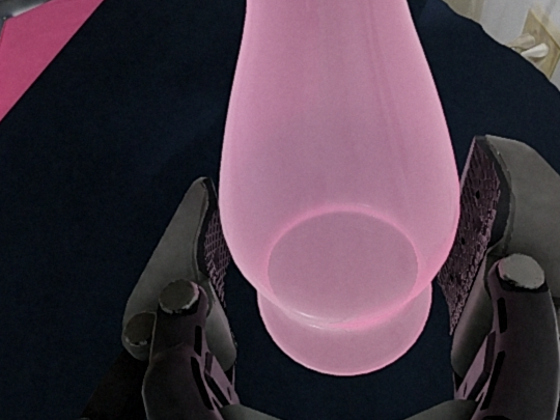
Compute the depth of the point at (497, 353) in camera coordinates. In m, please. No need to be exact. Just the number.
0.07
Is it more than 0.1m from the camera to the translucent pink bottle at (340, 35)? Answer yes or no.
no
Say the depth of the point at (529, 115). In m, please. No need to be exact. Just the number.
0.24
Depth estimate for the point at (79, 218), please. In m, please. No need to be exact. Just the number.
0.25
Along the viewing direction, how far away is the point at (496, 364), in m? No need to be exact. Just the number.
0.07
